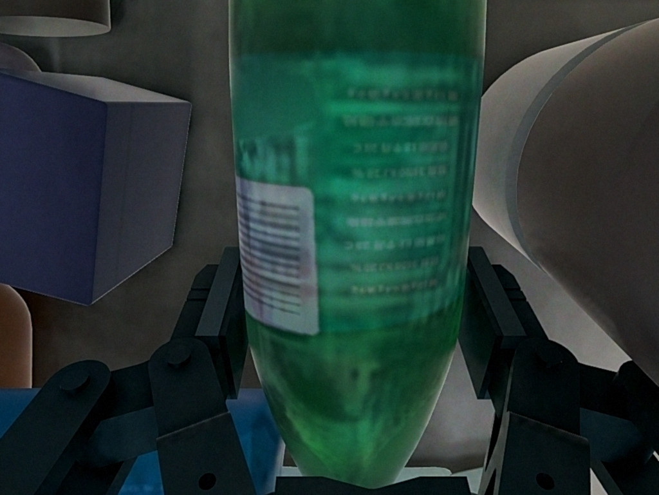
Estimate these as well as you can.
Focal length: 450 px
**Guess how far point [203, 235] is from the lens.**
173 millimeters

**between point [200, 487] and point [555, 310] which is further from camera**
point [555, 310]

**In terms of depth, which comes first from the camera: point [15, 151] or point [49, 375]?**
point [15, 151]

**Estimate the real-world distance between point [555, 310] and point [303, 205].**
124 millimeters

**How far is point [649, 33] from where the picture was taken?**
70 millimeters

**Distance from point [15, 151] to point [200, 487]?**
95 millimeters

